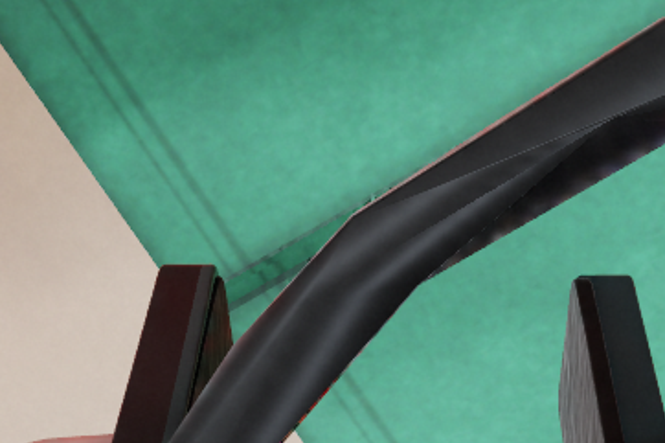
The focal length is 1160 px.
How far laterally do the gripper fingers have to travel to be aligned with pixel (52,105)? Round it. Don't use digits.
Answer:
left: seven centimetres
